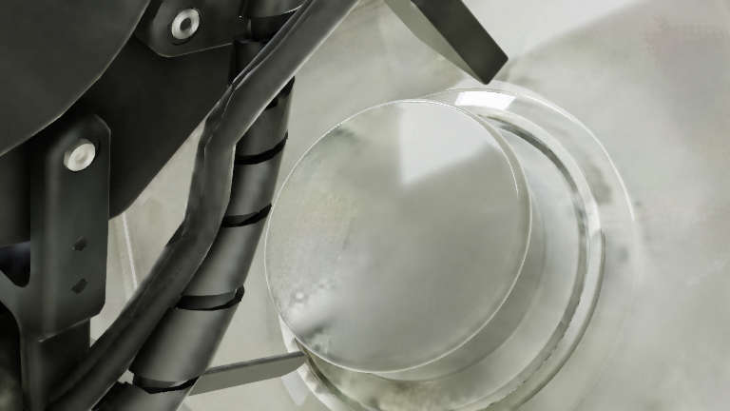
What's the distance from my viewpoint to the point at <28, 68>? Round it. I'd estimate 23 cm.
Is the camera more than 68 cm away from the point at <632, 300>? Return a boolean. false
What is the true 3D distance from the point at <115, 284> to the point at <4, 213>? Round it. About 18 cm.
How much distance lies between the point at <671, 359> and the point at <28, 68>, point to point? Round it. It comes to 20 cm.
